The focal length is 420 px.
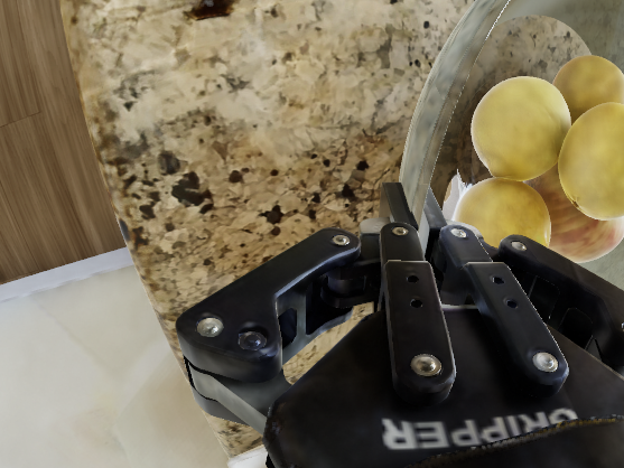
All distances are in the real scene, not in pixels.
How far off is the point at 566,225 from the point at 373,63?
15.1cm

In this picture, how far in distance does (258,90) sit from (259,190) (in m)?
0.06

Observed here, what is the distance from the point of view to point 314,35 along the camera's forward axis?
197mm

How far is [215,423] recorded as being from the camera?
1.009ft

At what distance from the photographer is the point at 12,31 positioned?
783mm

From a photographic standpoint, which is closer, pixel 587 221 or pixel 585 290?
pixel 585 290

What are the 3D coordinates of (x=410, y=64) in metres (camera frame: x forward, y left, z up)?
(0.221, -0.055, 0.096)

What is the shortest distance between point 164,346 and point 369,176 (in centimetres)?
71.6

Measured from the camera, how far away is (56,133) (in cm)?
94.6

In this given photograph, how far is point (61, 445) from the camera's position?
0.61m

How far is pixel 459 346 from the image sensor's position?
85 millimetres

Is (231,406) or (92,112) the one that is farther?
(92,112)

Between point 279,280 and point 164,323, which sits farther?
point 164,323

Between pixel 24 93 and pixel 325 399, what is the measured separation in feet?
3.79

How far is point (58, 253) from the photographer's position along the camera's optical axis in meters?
1.09

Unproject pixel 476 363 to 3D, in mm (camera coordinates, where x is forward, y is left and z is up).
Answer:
(81, -34, -27)

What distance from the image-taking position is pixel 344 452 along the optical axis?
0.06 m
